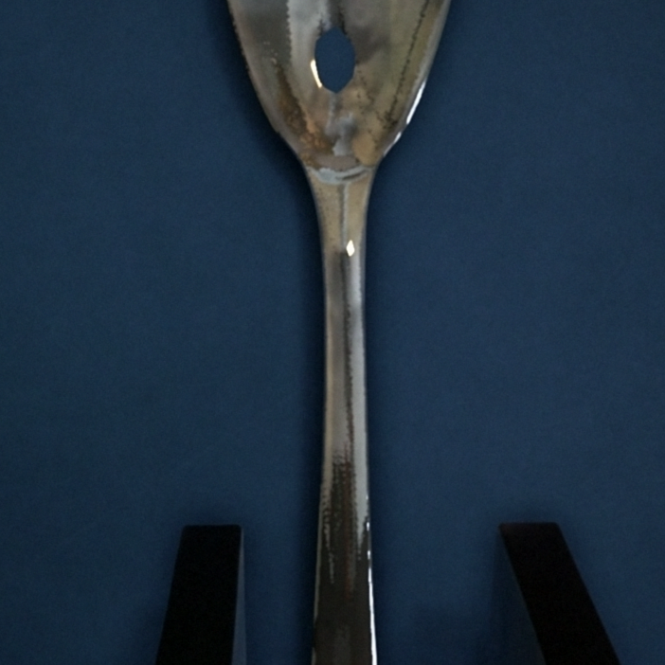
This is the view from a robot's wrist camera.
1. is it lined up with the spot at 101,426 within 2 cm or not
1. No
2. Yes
1.
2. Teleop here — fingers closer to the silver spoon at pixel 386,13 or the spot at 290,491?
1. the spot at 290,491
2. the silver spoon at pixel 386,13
1.
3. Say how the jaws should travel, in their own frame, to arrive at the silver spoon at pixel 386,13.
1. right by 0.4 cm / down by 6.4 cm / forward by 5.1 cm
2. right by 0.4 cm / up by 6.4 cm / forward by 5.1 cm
2.
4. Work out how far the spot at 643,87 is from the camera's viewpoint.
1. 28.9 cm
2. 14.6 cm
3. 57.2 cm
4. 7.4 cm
2.
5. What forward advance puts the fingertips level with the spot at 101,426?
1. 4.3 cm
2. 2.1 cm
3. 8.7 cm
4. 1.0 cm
2.
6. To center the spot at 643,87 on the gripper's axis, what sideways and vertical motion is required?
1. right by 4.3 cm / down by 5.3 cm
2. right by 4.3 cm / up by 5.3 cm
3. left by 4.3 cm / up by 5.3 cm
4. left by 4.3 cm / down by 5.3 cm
2.
